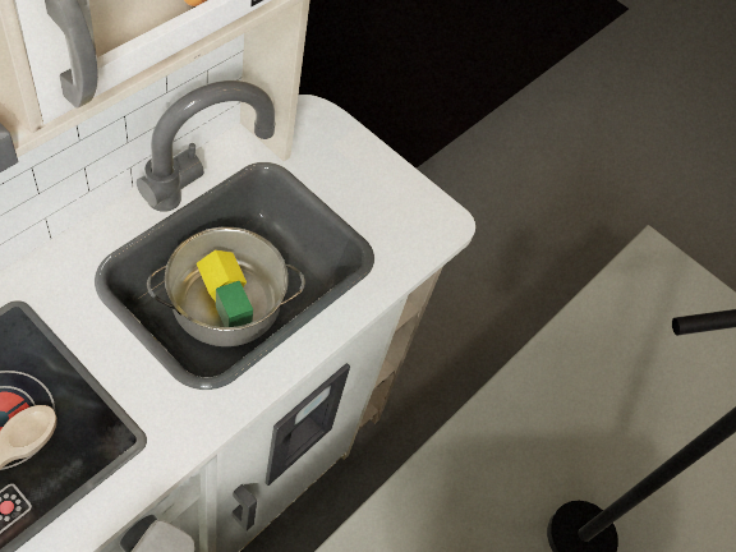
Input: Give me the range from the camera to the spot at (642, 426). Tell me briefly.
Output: About 95.0 cm from the camera.
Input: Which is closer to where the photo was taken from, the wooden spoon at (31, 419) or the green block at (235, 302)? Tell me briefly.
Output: The wooden spoon sits closer.
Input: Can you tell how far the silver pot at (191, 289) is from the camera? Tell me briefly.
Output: 88.9 cm or so.
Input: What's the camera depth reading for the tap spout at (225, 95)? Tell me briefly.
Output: I'd estimate 78.1 cm.
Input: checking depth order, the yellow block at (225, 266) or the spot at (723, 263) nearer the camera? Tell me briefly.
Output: That would be the yellow block at (225, 266).
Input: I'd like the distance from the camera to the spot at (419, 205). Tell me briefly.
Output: Approximately 92.0 cm.
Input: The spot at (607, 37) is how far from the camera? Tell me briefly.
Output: The depth is 197.6 cm.
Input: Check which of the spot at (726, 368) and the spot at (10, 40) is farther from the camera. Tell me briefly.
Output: the spot at (726, 368)
